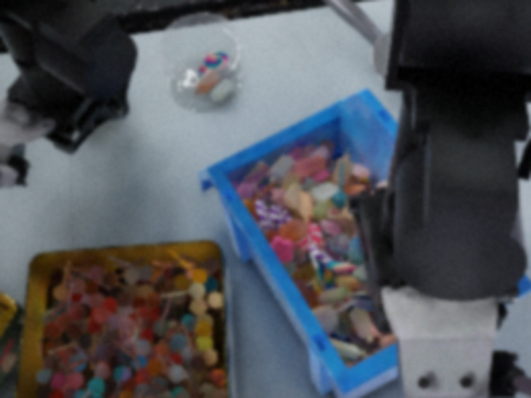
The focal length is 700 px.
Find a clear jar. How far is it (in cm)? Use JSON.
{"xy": [220, 91], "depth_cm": 69.9}
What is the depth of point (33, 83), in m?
0.599
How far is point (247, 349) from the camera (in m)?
0.593
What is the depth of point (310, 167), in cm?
61.1
